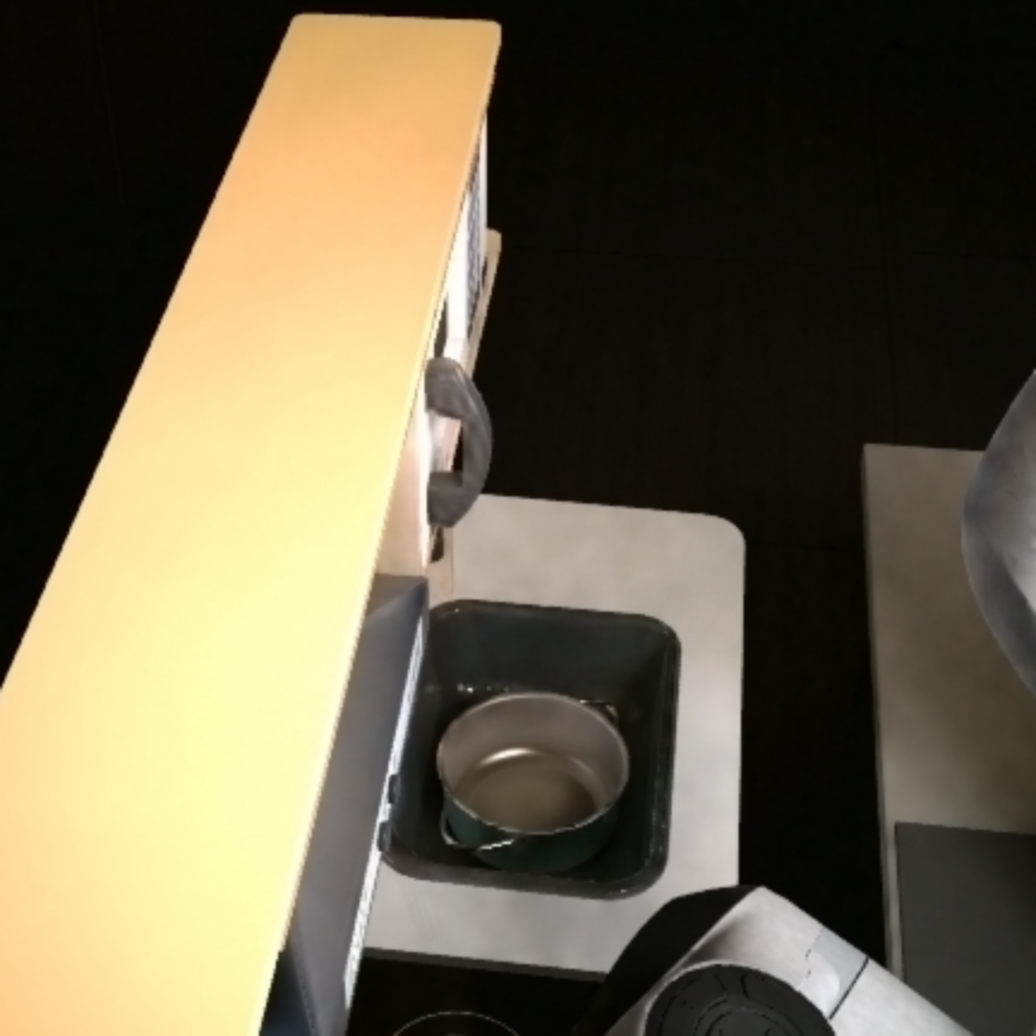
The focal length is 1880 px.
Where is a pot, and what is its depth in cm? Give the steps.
Position in the image: (552, 804)
Opposite edges: (441, 782), (625, 782)
Size in the image = 625 - 441 = 184 px
Real size ≈ 11.5 cm
Depth = focal length · real size / size in the image = 1880 · 11.5 / 184 = 117.5 cm
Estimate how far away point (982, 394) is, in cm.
237.2
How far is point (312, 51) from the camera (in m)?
1.064
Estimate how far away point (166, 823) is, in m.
0.634
